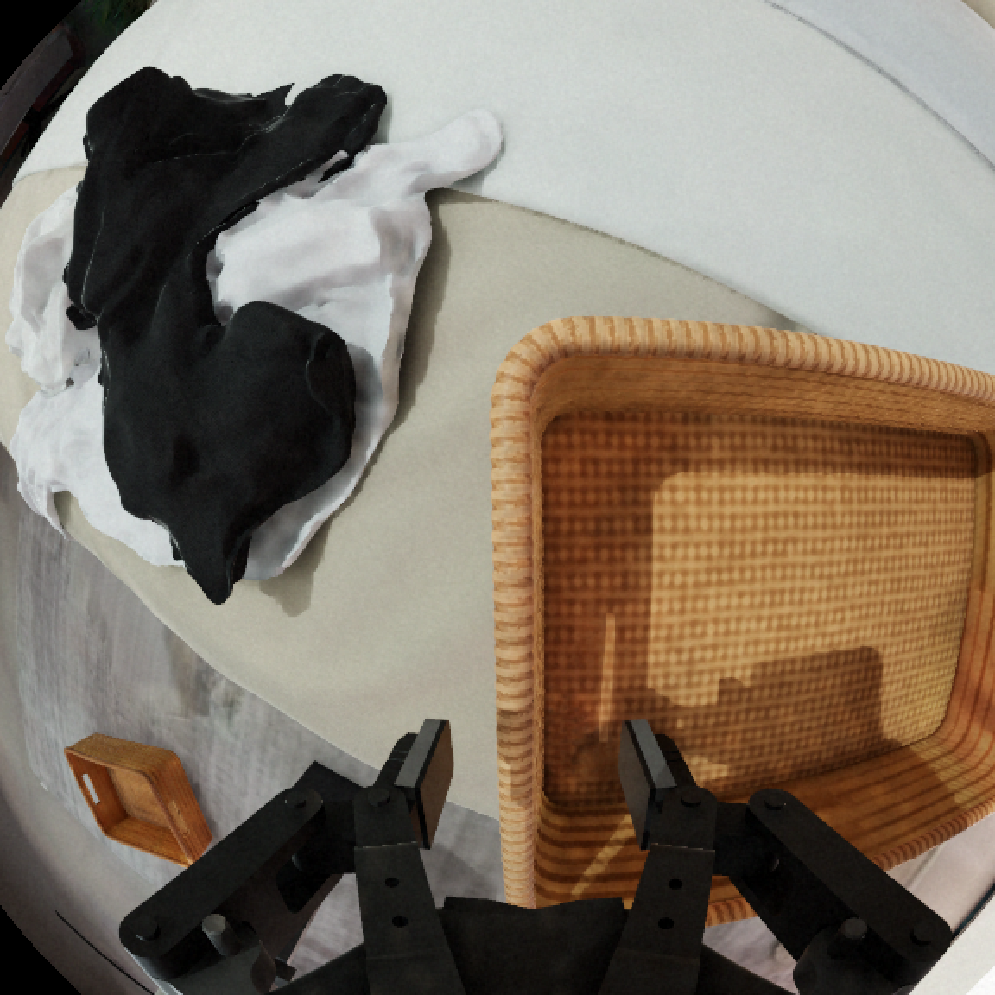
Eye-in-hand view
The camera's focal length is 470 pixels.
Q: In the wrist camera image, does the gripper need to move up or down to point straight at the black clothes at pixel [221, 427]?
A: Up
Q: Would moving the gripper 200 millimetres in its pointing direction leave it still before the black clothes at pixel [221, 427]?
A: No
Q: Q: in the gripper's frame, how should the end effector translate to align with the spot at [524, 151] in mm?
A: Left 9 millimetres, up 312 millimetres
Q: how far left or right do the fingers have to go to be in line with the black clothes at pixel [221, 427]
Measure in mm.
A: Left 180 millimetres
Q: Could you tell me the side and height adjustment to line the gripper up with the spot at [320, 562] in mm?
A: Left 144 millimetres, up 25 millimetres
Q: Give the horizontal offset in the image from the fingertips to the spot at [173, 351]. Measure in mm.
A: Left 225 millimetres
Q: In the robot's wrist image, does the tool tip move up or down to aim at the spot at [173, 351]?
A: Up
